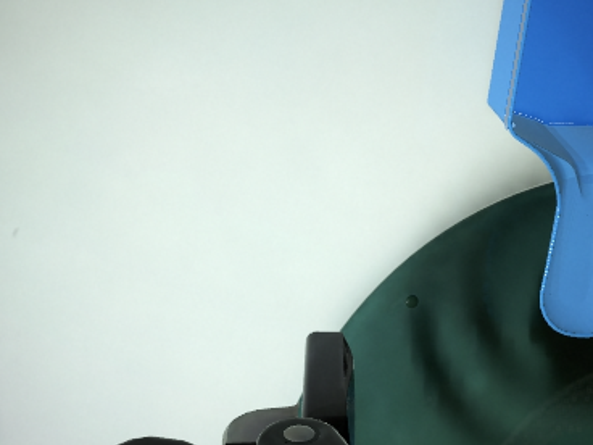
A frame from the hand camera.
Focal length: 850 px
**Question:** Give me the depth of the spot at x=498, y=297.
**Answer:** 26.1cm.

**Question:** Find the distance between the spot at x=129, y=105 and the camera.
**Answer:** 25.3cm.

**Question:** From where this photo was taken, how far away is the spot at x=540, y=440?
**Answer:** 26.2cm.

